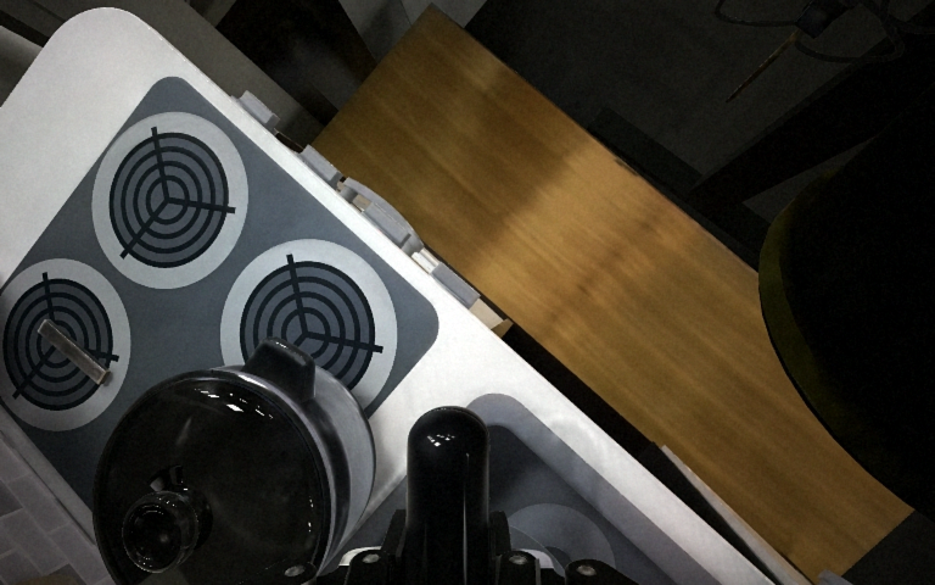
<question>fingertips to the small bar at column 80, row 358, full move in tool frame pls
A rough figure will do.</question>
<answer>left: 25 cm, up: 7 cm, forward: 10 cm</answer>
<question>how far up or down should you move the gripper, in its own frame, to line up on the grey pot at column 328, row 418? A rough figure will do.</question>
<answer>up: 4 cm</answer>
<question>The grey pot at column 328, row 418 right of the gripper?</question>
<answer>no</answer>
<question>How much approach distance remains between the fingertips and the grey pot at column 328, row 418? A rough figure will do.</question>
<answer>around 4 cm</answer>
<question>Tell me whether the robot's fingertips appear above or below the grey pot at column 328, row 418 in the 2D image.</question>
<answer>below</answer>
